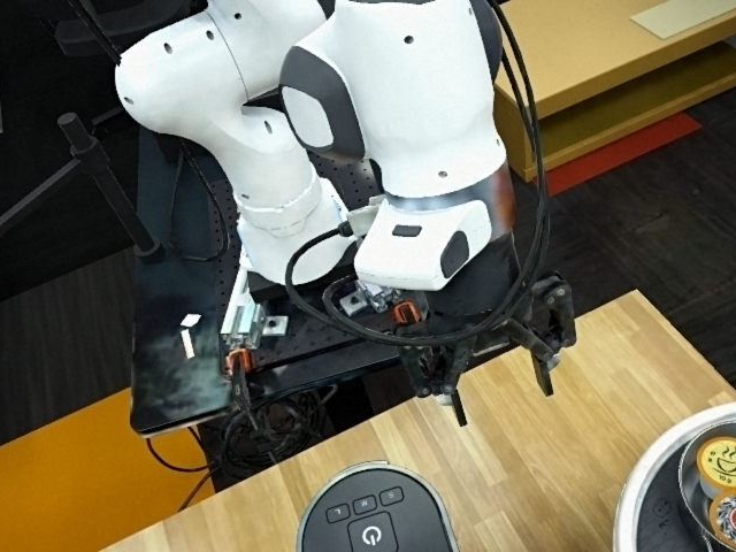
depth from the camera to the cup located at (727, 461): 589 mm.
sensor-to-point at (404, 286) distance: 449 mm.
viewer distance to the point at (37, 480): 1897 mm.
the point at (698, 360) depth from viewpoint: 918 mm.
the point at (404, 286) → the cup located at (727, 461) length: 349 mm.
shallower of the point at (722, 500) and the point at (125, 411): The point at (722, 500).
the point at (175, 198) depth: 1316 mm.
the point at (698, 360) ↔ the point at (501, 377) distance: 258 mm.
